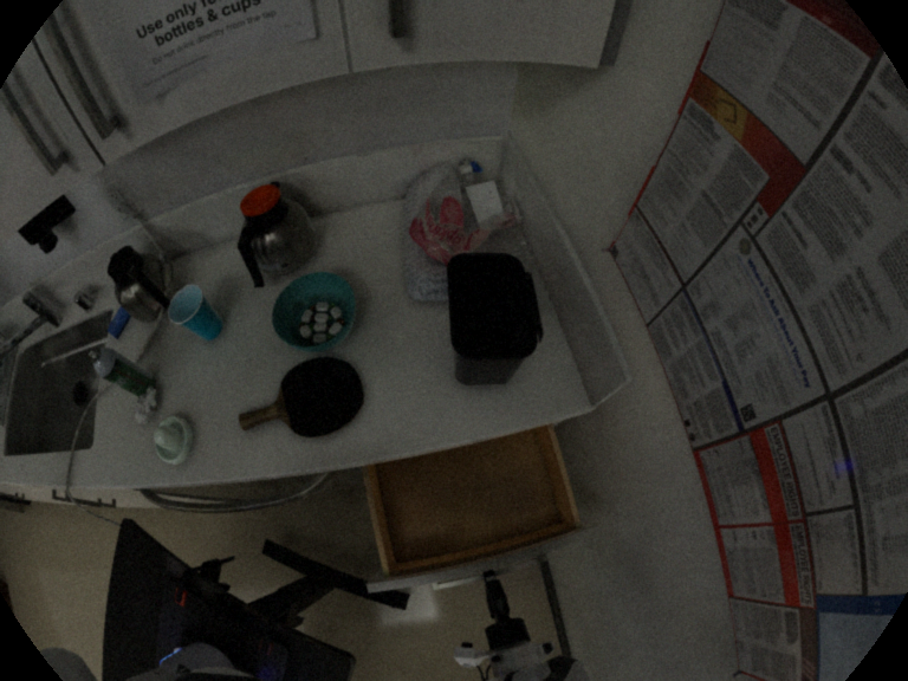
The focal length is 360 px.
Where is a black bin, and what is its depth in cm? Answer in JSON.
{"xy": [487, 339], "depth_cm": 68.9}
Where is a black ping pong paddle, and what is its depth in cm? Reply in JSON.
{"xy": [317, 394], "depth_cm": 62.3}
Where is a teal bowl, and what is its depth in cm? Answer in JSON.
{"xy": [324, 286], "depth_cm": 70.4}
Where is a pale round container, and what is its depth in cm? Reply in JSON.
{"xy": [169, 429], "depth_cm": 54.1}
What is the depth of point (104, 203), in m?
0.54
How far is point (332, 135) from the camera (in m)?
0.66
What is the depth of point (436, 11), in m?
0.26
